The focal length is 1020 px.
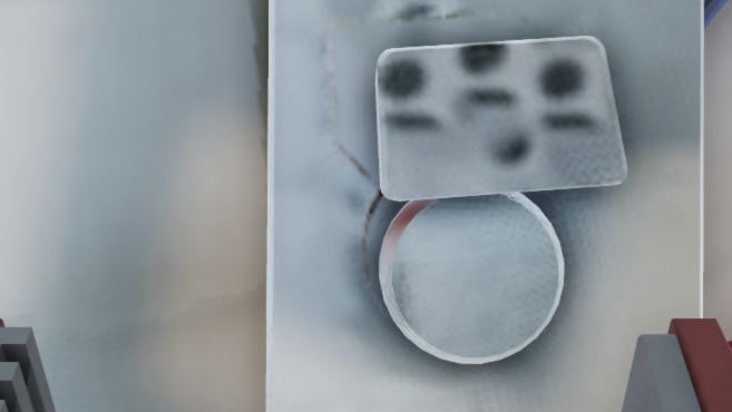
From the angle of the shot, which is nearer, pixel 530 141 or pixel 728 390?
pixel 728 390

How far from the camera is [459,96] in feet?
0.410

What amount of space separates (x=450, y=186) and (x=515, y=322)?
2.1cm

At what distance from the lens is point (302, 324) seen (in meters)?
0.146

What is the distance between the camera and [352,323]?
0.146 m

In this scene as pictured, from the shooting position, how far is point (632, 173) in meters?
0.146

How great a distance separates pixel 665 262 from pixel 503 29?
0.041 meters

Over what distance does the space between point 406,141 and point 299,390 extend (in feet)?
0.140

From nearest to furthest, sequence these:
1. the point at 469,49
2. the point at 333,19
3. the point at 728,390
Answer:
the point at 728,390 < the point at 469,49 < the point at 333,19

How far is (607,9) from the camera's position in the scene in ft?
0.477

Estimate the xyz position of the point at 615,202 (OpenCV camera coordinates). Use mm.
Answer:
(36, -1, 146)

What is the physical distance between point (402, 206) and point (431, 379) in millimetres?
25

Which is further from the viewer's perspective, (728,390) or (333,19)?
(333,19)

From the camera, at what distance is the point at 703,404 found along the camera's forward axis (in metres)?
0.080

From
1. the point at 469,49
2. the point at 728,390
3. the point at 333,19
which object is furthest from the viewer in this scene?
the point at 333,19

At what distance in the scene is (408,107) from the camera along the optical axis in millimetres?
125

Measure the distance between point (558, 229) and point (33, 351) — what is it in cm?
8.2

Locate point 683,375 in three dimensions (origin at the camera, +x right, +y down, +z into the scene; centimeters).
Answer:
(2.6, 1.4, 8.2)

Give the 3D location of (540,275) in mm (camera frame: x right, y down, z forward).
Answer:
(23, 9, 133)

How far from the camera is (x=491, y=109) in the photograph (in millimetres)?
125

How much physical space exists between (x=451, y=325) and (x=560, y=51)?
0.037m

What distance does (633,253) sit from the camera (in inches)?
5.74

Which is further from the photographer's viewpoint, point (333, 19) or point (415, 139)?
point (333, 19)
